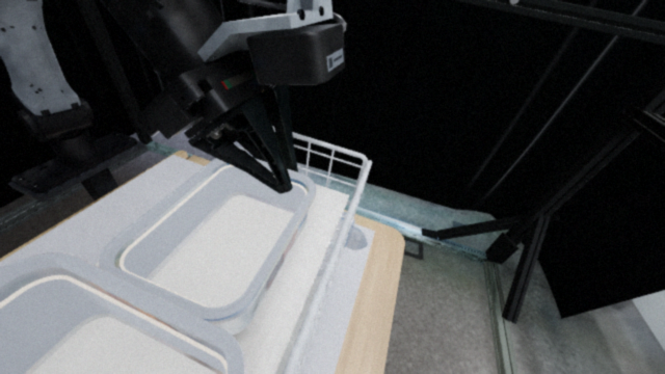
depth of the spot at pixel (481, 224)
110.5 centimeters

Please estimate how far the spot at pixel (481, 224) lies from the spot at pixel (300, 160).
98.8 centimeters

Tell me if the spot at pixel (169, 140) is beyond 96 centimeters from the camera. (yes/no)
Yes

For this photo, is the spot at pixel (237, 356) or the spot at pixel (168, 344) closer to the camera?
The spot at pixel (237, 356)

